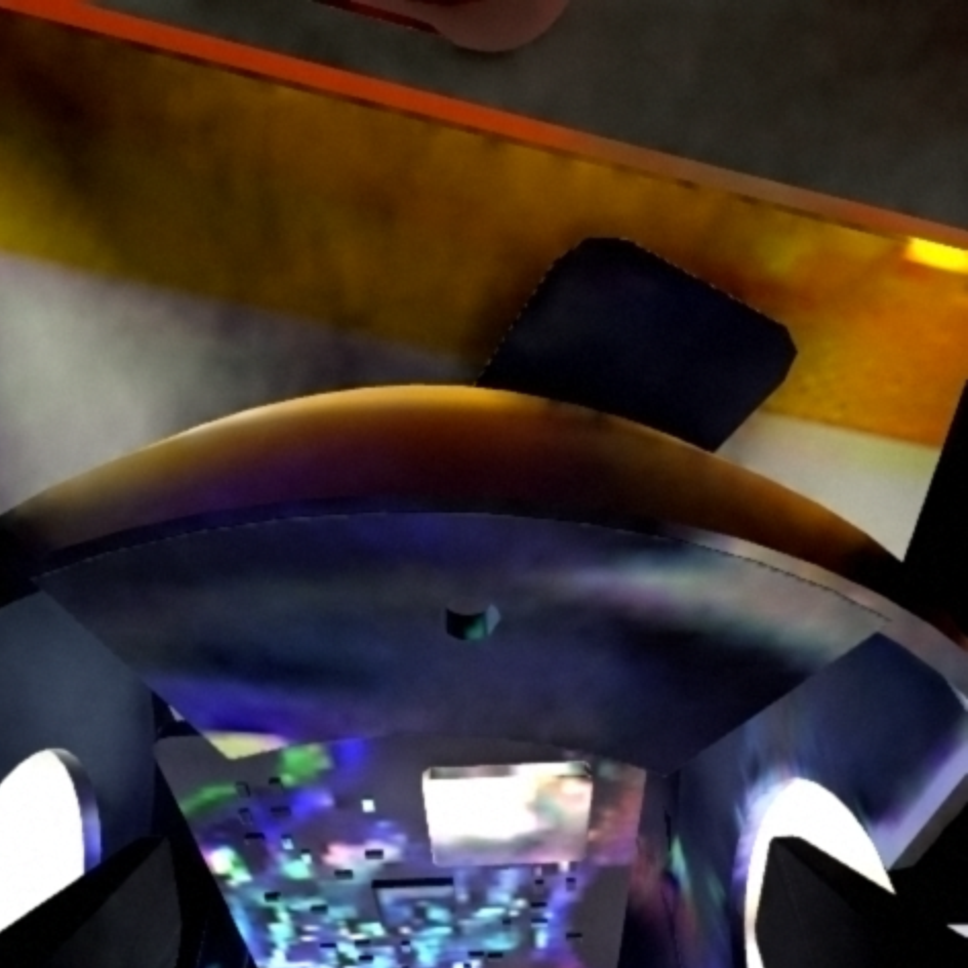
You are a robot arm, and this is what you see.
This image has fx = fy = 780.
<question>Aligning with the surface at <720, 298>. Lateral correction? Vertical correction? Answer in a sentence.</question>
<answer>The move is 2.2 cm to the right and 6.1 cm up.</answer>
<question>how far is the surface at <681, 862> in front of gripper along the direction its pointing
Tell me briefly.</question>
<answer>1.7 cm or so.</answer>
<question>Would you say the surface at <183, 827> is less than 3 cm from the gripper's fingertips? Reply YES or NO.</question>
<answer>NO</answer>
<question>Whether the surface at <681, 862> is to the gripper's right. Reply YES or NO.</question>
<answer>YES</answer>
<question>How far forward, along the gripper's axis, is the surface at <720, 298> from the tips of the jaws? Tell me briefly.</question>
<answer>Something like 0.5 cm.</answer>
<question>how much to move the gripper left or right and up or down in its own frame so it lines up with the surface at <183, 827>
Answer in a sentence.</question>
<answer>In gripper coordinates, pointing the fingers straight at the surface at <183, 827> calls for a shift of 3.9 cm to the left and 1.1 cm down.</answer>
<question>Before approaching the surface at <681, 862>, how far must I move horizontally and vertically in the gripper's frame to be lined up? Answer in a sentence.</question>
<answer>The alignment correction needed for the surface at <681, 862> in the gripper's frame is 3.0 cm to the right and 1.4 cm down.</answer>
